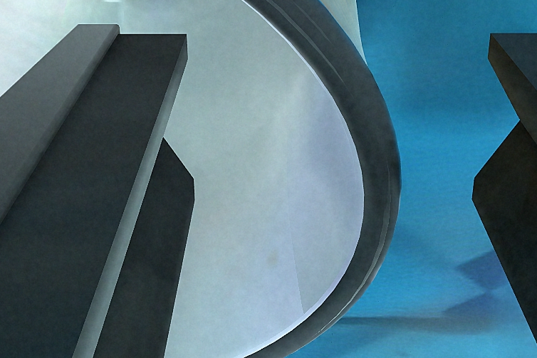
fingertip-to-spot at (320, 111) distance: 0.007 m.
